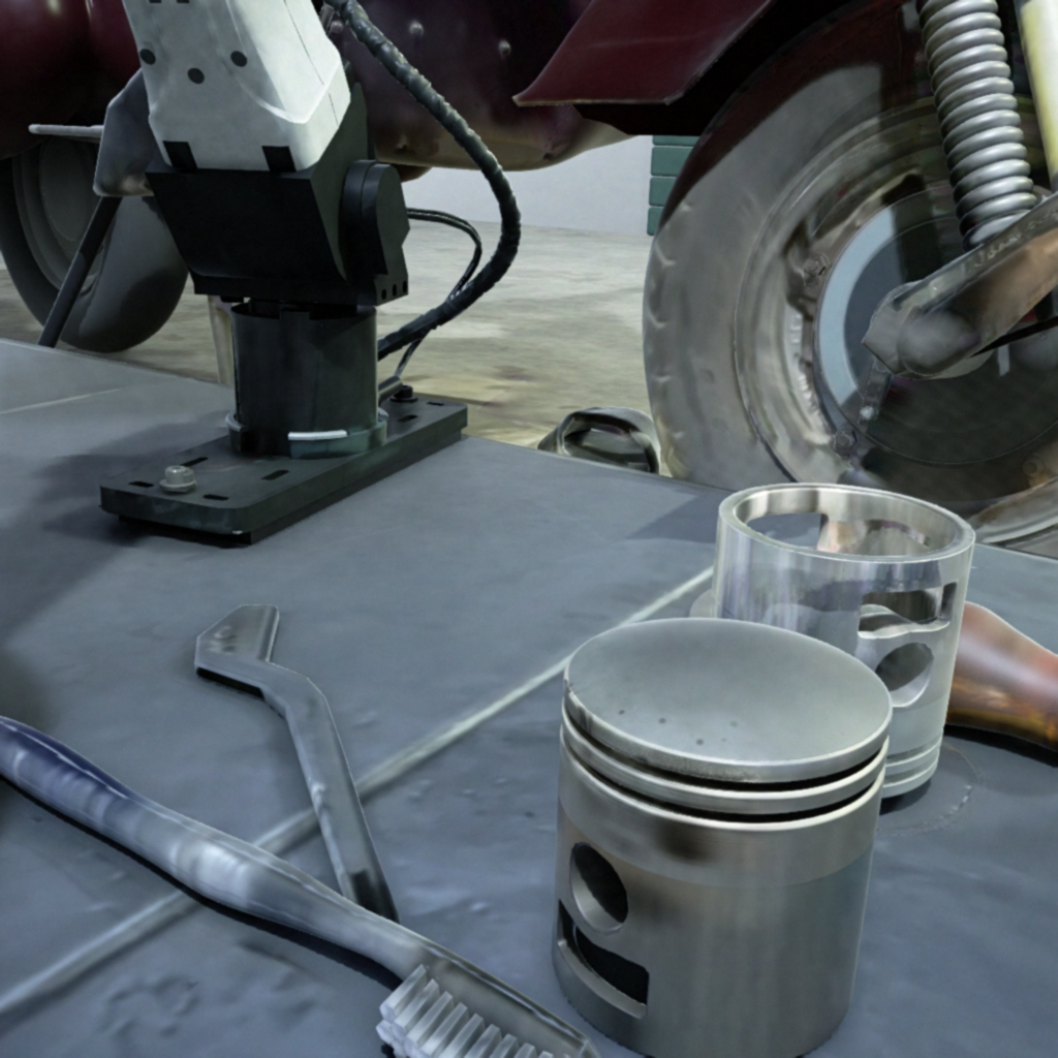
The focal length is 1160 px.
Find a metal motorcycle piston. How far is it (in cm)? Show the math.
Pixel: (747, 760)
Endpoints: (556, 829), (873, 849)
Size in pixels = √((873 - 556)² + (849 - 829)²) = 318 px
Real size ≈ 5.4 cm
Distance from the camera = focal length · real size / size in pixels = 1160 · 5.4 / 318 = 19.7 cm
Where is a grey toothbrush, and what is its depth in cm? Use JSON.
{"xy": [457, 995], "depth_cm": 19.3}
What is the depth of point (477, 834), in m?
0.263
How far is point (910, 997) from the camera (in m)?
0.217
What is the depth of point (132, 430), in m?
0.595
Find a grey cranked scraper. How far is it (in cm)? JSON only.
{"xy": [231, 647], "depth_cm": 34.0}
